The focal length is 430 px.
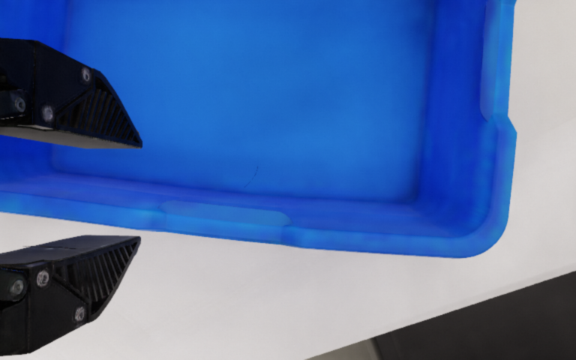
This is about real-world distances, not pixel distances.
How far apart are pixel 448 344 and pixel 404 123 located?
0.642m

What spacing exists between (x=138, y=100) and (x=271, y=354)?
0.678 ft

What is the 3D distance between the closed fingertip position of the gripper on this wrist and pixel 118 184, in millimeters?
108

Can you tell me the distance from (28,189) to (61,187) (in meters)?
0.019

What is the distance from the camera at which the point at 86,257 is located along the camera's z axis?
0.473ft

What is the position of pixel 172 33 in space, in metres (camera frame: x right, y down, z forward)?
(-0.085, -0.107, 0.316)

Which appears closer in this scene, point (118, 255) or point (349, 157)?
point (118, 255)

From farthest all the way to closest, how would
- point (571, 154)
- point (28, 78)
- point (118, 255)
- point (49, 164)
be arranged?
point (571, 154)
point (49, 164)
point (118, 255)
point (28, 78)

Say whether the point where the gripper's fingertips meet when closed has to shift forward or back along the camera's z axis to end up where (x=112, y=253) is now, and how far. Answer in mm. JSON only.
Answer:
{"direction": "back", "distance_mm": 28}

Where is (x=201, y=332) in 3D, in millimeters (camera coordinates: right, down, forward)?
(-62, 109, 309)

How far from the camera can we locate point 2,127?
0.120 meters

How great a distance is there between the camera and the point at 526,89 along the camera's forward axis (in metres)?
0.328

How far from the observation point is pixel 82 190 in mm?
262

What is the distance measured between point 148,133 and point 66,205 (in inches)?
3.72

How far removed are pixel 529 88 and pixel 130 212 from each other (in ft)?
0.977

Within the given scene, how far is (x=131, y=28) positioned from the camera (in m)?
0.315

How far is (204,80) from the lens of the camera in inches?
12.43

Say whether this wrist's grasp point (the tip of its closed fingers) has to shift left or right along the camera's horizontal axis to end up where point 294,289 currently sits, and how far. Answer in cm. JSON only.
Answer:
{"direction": "right", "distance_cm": 8.1}

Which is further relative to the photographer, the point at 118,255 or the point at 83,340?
the point at 83,340

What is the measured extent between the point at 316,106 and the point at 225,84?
0.069 m

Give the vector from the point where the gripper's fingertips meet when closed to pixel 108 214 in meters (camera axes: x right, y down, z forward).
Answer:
(-0.021, 0.013, 0.043)

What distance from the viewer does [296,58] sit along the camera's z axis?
1.048 feet

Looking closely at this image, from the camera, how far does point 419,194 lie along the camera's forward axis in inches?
12.33

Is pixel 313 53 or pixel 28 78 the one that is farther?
pixel 313 53

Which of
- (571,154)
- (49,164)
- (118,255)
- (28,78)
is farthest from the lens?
(571,154)

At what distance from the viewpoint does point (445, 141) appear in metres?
0.290

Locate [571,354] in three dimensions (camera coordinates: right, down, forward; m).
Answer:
(0.537, 0.330, 0.817)
